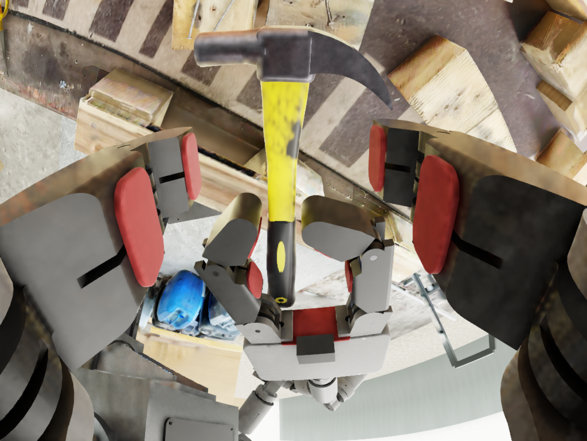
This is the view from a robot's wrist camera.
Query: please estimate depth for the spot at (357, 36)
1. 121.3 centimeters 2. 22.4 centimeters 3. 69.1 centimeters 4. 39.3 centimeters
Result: 2
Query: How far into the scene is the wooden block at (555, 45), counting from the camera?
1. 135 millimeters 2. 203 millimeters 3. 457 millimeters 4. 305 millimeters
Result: 2
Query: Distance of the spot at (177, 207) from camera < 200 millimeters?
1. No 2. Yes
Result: 2
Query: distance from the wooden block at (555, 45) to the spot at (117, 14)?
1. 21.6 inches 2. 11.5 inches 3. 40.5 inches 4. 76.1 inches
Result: 1
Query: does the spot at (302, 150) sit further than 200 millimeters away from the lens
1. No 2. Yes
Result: 2
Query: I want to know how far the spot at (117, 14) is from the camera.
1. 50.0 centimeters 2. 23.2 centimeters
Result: 2
